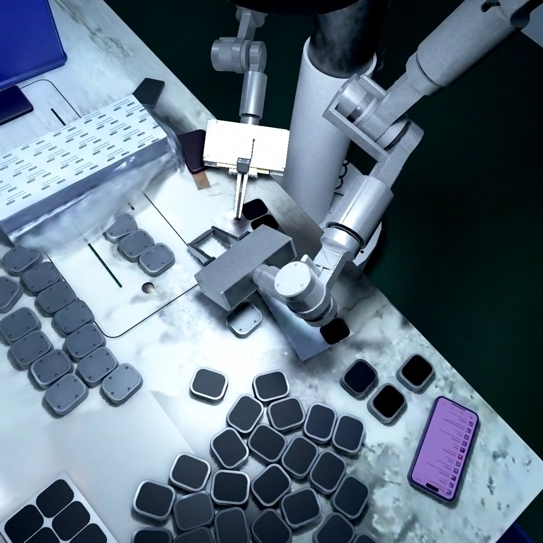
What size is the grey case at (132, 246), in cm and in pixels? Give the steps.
Actual size ~ 6.4 cm
Opposite edges: (123, 256), (147, 232)
Size in pixels = sqrt((147 - 123)**2 + (256 - 232)**2) = 34 px
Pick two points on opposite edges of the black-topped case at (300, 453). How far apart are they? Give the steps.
Actual size ~ 6.4 cm
Opposite edges: (289, 474), (309, 439)
Size in pixels = sqrt((309 - 289)**2 + (474 - 439)**2) = 40 px
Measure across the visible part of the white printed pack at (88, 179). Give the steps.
Actual size ~ 22.2 cm
Opposite edges: (63, 126), (110, 226)
Size in pixels = sqrt((110 - 63)**2 + (226 - 126)**2) = 110 px
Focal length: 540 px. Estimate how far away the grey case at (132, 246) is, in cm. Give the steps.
Distance from the camera = focal length * actual size / size in pixels = 540 * 6.4 / 34 = 101.6 cm
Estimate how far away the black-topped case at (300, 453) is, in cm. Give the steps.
Distance from the camera = focal length * actual size / size in pixels = 540 * 6.4 / 40 = 86.4 cm
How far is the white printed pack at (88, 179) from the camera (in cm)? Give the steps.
Distance from the camera = focal length * actual size / size in pixels = 540 * 22.2 / 110 = 109.0 cm
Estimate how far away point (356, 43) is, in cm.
105.0
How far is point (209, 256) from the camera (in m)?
0.987
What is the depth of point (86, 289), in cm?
101.1
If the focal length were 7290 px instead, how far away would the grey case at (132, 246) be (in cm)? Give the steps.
Distance from the camera = focal length * actual size / size in pixels = 7290 * 6.4 / 34 = 1372.2 cm
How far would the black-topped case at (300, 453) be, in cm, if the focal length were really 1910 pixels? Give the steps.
Distance from the camera = focal length * actual size / size in pixels = 1910 * 6.4 / 40 = 305.6 cm
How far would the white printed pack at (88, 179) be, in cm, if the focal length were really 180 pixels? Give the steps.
Distance from the camera = focal length * actual size / size in pixels = 180 * 22.2 / 110 = 36.3 cm
